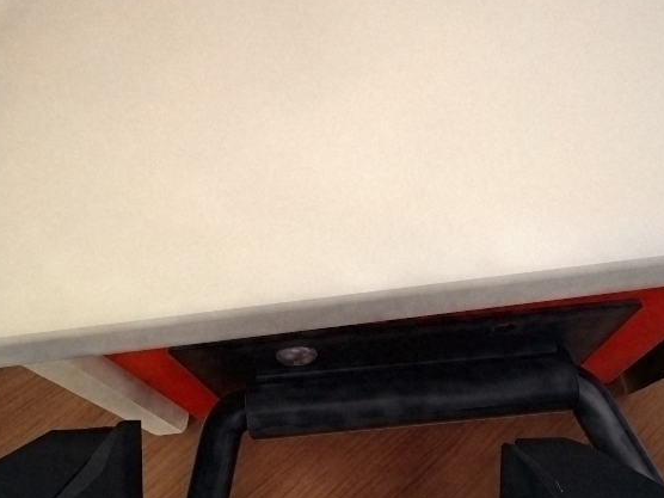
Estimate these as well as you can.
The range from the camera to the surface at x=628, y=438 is 10.6cm.
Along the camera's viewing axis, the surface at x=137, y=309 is 6.5cm out.
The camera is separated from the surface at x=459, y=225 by 6.7cm.
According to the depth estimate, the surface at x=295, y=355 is 10.5cm from the camera.
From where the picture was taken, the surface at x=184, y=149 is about 7.6cm away.
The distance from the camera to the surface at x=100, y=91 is 8.2cm.
